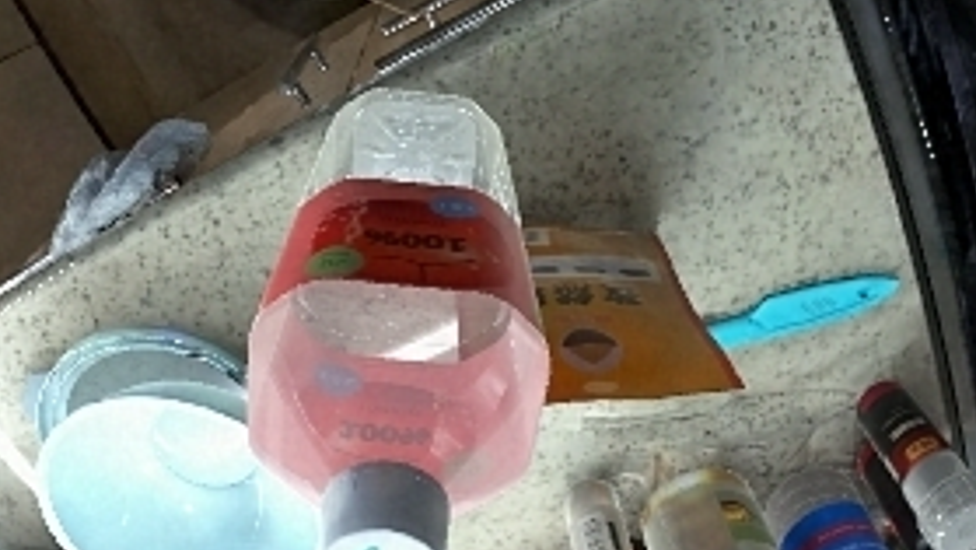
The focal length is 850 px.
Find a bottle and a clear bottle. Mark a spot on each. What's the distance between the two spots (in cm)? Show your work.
Bottle: pixel (358, 320), depth ~ 22.7 cm
Clear bottle: pixel (816, 509), depth ~ 51.3 cm
Gap across the image ~ 34.0 cm
Depth gap = 51.3 - 22.7 = 28.6 cm
Total distance = sqrt(gap across the image**2 + depth gap**2) = sqrt(34.0**2 + 28.6**2) = 44.4 cm
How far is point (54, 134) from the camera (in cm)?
113.5
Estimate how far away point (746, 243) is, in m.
0.487
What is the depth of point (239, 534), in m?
0.539
